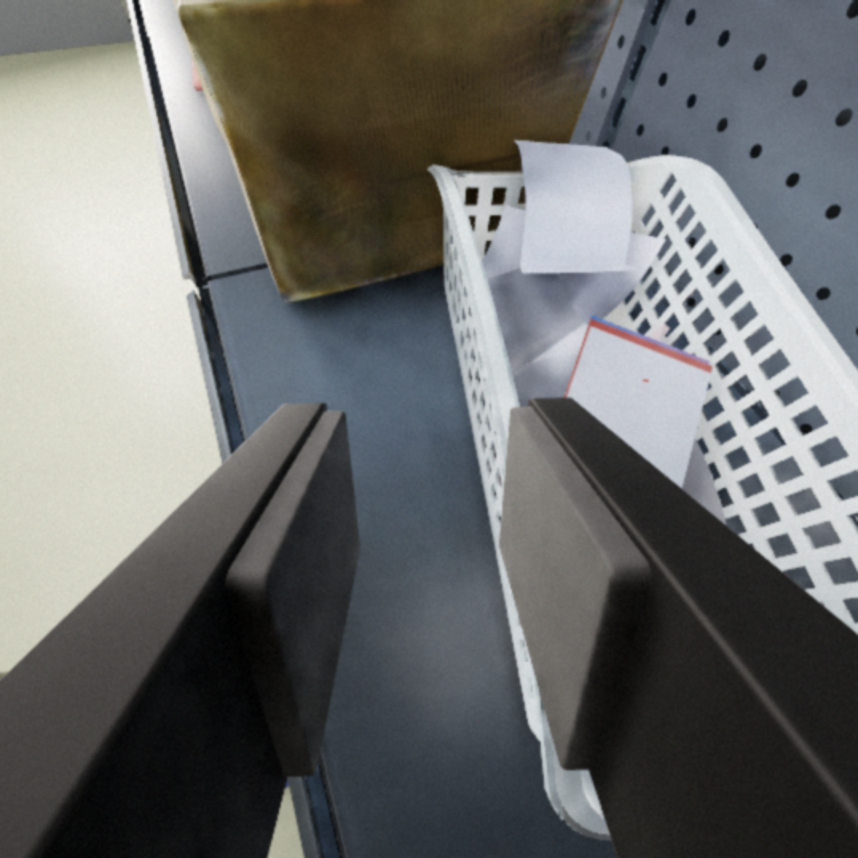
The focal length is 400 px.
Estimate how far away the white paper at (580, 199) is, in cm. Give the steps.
Actual size ≈ 6.7 cm
Endpoints: (578, 145), (583, 272)
Apparent size = √((583 − 578)² + (272 − 145)²) = 127 px
Depth = focal length × actual size / apparent size = 400 × 6.7 / 127 = 21.1 cm
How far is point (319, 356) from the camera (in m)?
0.23
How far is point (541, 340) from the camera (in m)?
0.21
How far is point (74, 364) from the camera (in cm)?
148.5
